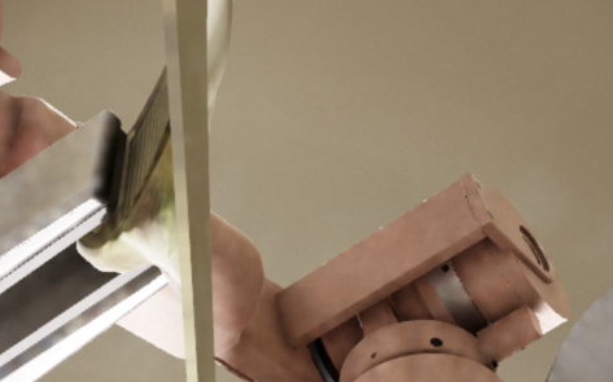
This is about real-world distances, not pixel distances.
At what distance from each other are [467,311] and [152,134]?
1.395ft

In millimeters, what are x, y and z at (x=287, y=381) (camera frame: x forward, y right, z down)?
(605, -10, 102)

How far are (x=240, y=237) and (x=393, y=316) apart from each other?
9.5 centimetres

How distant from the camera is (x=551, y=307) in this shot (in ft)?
1.938

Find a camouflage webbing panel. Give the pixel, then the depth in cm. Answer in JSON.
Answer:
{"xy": [165, 180], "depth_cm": 16.7}

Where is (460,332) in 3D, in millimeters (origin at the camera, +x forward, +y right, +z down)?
(583, 79, 72)

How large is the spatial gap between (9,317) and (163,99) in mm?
57

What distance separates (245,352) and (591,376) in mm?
395

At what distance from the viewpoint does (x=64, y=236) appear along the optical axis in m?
0.188

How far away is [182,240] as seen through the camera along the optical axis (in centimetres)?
7.8

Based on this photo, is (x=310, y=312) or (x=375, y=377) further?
(x=310, y=312)

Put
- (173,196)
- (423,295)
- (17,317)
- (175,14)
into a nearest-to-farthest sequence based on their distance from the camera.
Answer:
1. (175,14)
2. (173,196)
3. (17,317)
4. (423,295)

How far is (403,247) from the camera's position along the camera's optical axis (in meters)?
0.591

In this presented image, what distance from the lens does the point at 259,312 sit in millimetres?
605

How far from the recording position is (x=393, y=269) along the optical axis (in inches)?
23.15

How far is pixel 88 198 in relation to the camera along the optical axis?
0.183 meters

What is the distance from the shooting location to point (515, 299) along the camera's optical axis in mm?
586

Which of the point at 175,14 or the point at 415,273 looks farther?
the point at 415,273
